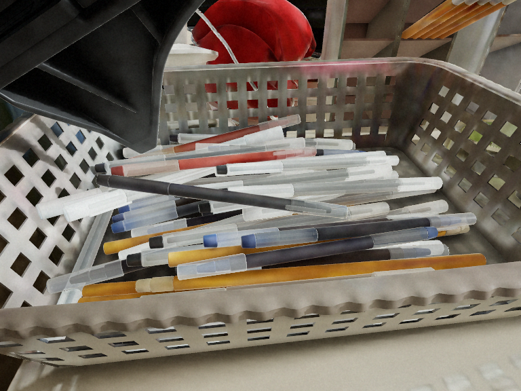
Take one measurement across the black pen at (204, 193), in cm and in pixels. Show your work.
True span ≈ 14.1 cm
Opposite edges: (96, 180), (347, 212)
Span in the image = √((347 − 96)² + (212 − 180)²) = 253 px
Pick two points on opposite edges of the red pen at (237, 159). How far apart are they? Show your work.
True span ≈ 14.1 cm
Opposite edges: (111, 172), (316, 151)
Span in the image = √((316 − 111)² + (172 − 151)²) = 206 px
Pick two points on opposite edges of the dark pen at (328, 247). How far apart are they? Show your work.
True span ≈ 14.0 cm
Opposite edges: (177, 273), (436, 229)
Span in the image = √((436 − 177)² + (273 − 229)²) = 263 px
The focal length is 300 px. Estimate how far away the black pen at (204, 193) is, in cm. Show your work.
Depth = focal length × true span ÷ span in the image = 300 × 14.1 ÷ 253 = 16.7 cm
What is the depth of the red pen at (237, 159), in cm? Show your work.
Depth = focal length × true span ÷ span in the image = 300 × 14.1 ÷ 206 = 20.5 cm
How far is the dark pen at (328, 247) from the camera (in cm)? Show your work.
Depth = focal length × true span ÷ span in the image = 300 × 14.0 ÷ 263 = 16.0 cm
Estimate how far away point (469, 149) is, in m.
0.205
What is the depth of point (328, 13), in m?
0.314
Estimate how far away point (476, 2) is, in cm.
19.6
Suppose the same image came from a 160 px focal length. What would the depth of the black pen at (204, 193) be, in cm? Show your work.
Depth = focal length × true span ÷ span in the image = 160 × 14.1 ÷ 253 = 8.9 cm
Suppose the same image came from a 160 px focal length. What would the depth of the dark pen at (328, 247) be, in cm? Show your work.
Depth = focal length × true span ÷ span in the image = 160 × 14.0 ÷ 263 = 8.5 cm
